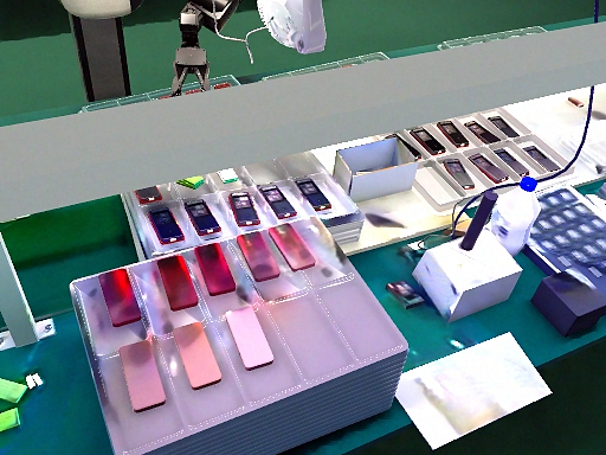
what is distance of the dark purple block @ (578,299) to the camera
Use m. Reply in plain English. About 1.25 m.
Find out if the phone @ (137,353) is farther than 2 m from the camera nope
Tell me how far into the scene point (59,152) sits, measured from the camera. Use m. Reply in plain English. Roughly 0.51 m.
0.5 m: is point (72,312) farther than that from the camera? yep
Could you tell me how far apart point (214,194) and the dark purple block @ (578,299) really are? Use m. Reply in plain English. Straight line: 0.82 m.
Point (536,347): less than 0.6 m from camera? nope
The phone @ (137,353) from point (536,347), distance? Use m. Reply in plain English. It comes to 0.81 m.
